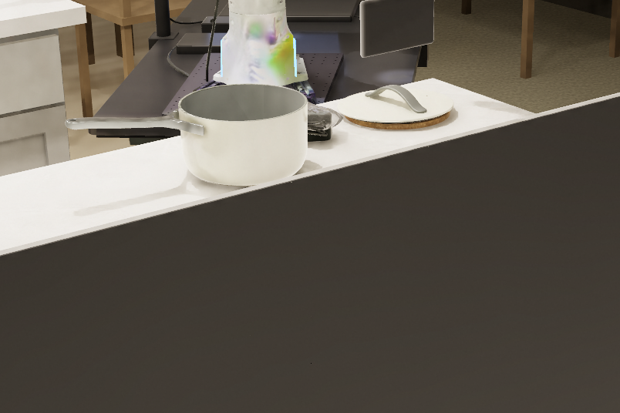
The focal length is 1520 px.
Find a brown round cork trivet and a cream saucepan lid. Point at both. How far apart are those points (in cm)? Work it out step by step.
Brown round cork trivet: pixel (443, 117), depth ≈ 259.9 cm
Cream saucepan lid: pixel (392, 98), depth ≈ 267.7 cm
Offset across the image ≈ 9.5 cm
Depth offset = 267.7 - 259.9 = 7.8 cm
Total distance = √(offset across the image² + depth offset²) = √(9.5² + 7.8²) = 12.3 cm
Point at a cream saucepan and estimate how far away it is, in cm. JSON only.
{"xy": [229, 153], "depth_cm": 228.9}
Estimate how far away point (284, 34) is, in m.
2.937
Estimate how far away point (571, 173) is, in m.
2.196
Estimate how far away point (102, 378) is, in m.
1.832
